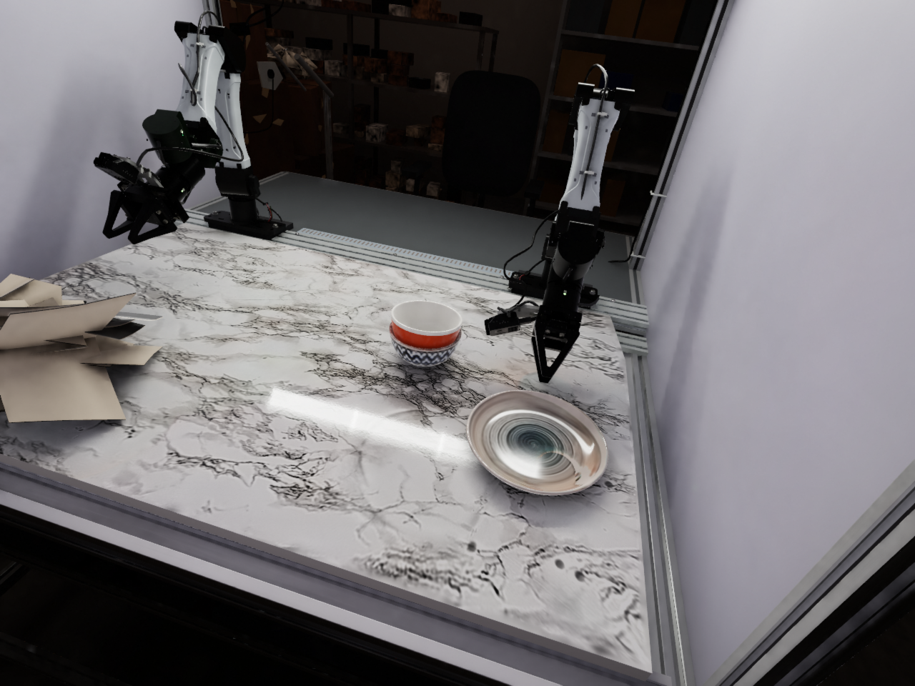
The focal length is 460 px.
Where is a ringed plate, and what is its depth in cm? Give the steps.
Pixel: (510, 438)
Endpoints: (467, 419), (606, 466)
Apparent size = sqrt((606 - 467)^2 + (466 - 419)^2) = 147 px
Physical size: about 19.4 cm
Depth = focal length * physical size / apparent size = 460 * 19.4 / 147 = 60.7 cm
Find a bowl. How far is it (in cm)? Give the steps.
Pixel: (419, 327)
Endpoints: (391, 324), (461, 324)
Apparent size = 461 - 391 = 70 px
Physical size: about 11.1 cm
Depth = focal length * physical size / apparent size = 460 * 11.1 / 70 = 72.9 cm
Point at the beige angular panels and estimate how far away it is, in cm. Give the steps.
Pixel: (46, 378)
Endpoints: (81, 300), (81, 419)
Apparent size = 419 - 300 = 119 px
Physical size: about 14.7 cm
Depth = focal length * physical size / apparent size = 460 * 14.7 / 119 = 56.8 cm
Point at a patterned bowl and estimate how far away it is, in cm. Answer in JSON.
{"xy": [418, 359], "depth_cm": 72.9}
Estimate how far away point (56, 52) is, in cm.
88.7
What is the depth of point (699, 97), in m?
1.009
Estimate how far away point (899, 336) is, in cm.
30.1
